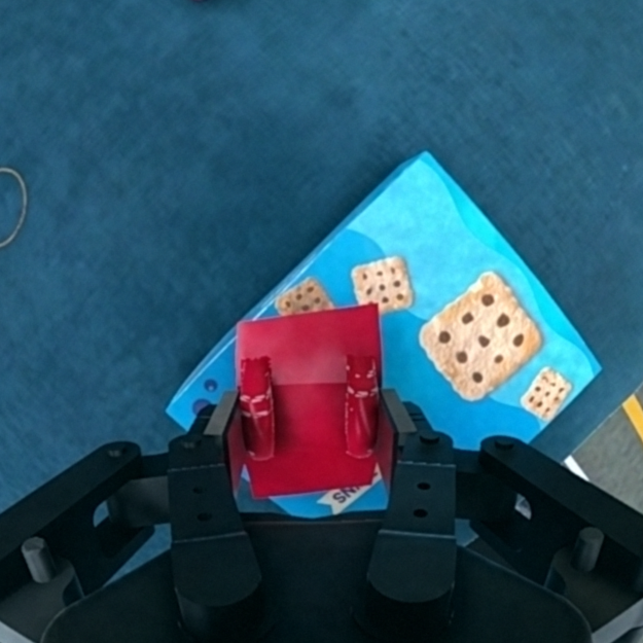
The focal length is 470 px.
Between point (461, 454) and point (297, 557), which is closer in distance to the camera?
point (297, 557)

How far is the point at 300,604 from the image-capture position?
0.061m

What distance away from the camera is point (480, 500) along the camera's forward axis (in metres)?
0.106

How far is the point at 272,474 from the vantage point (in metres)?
0.165

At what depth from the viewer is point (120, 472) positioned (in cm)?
9.7

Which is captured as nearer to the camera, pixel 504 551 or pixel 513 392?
pixel 504 551

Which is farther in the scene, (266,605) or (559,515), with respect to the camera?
(559,515)

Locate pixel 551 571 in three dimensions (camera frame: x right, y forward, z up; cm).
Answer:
(4.3, 7.3, -4.7)

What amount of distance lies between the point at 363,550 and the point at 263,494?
10.5 centimetres

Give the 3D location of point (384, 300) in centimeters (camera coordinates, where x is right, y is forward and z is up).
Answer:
(2.6, 19.3, 0.8)

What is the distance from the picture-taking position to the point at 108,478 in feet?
0.304

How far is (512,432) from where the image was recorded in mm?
209

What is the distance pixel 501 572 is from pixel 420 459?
0.129ft

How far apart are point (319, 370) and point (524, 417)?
0.377ft

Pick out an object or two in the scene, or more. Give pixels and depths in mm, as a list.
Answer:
- red rectangle [288,417]: 156 mm

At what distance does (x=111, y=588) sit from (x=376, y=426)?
0.096m

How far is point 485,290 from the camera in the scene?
193 mm

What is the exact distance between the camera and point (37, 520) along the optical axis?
74 millimetres
